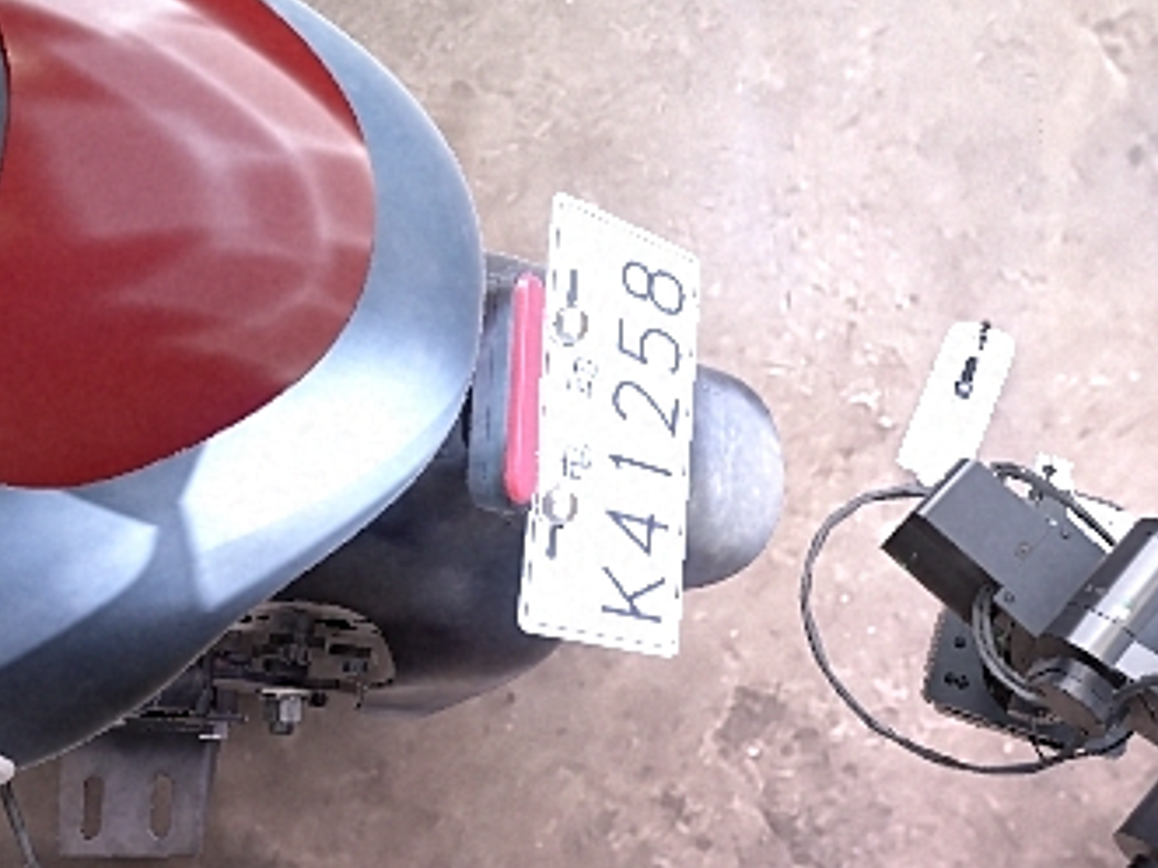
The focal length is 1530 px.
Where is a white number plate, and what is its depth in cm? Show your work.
Pixel: (624, 540)
Endpoints: (596, 643), (631, 224)
Span in the image = sqrt((631 - 596)^2 + (643 - 224)^2) = 420 px
Real span ≈ 17.9 cm
Depth = focal length * real span / span in the image = 1530 * 17.9 / 420 = 65.2 cm
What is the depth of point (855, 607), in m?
0.937
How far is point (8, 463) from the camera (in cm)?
36.0
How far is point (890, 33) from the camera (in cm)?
111.6
